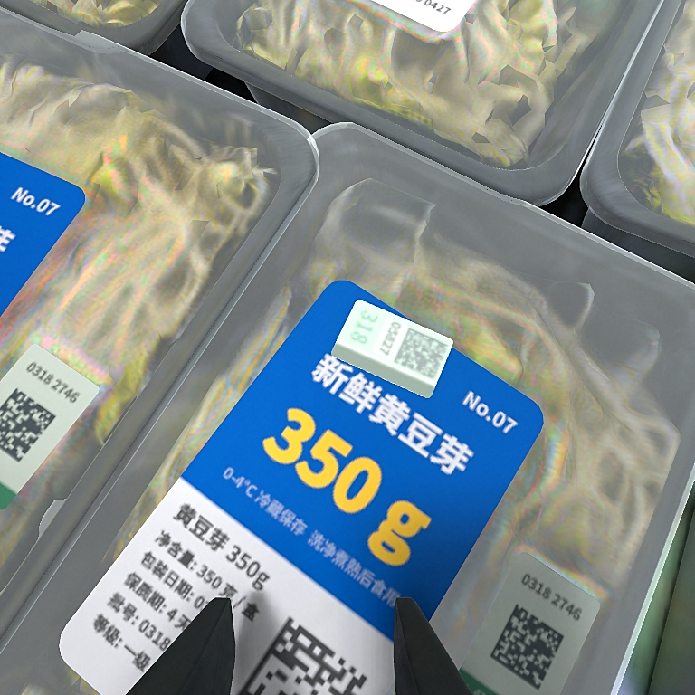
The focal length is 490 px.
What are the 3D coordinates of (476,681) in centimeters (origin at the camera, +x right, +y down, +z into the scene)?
(2.6, 6.6, 9.8)

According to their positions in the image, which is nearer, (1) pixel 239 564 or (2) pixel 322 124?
(1) pixel 239 564

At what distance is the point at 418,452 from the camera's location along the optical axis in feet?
0.36

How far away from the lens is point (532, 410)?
11.3cm

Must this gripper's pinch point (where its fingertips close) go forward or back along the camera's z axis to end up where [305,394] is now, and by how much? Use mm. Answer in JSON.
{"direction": "forward", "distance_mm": 23}

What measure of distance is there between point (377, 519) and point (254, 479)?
0.092ft

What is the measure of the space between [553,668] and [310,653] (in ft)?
0.16

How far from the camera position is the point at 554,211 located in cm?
18.1

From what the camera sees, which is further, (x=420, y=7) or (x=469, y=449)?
(x=420, y=7)

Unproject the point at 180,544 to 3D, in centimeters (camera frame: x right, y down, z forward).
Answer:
(-3.5, 4.2, 10.4)

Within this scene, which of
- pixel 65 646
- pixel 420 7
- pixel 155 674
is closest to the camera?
pixel 155 674

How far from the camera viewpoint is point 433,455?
10.9 cm

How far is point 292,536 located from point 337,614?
0.70 inches

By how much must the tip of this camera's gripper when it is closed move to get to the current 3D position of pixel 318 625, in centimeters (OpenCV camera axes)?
(0.0, 0.6, 1.0)

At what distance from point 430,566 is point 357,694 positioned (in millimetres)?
28

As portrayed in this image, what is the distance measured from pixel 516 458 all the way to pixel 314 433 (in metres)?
0.04

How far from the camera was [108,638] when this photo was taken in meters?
0.10

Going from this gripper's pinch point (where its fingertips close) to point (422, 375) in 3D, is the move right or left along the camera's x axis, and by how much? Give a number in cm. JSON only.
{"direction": "right", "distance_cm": 2.3}

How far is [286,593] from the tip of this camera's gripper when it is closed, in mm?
13

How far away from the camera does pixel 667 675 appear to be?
132 mm

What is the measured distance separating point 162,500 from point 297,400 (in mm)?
36

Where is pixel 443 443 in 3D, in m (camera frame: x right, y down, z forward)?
(0.021, 0.021, 0.110)

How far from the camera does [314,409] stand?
11.2cm

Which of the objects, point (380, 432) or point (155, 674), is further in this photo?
point (380, 432)

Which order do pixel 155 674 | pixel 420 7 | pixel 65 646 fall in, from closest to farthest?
pixel 155 674
pixel 65 646
pixel 420 7

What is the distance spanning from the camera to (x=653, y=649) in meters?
0.14

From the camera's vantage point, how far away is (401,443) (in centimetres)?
11.0
